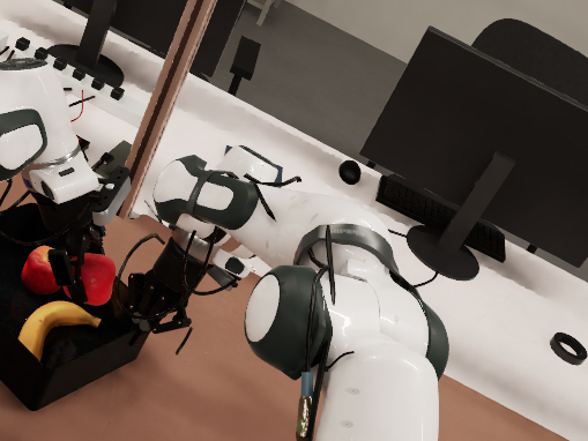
What depth would a depth sensor at the camera report for the yellow banana at 69,313?
A. 0.7 meters
B. 0.5 meters
C. 1.4 meters
D. 1.0 meters
-> C. 1.4 meters
From where the camera sits, does the pink red round fruit at 91,277 lie nearer than pixel 132,131?
A. No
B. Yes
-> B. Yes
Would pixel 552,313 be farther from the viewpoint than pixel 110,432?
A. Yes
B. No
-> A. Yes
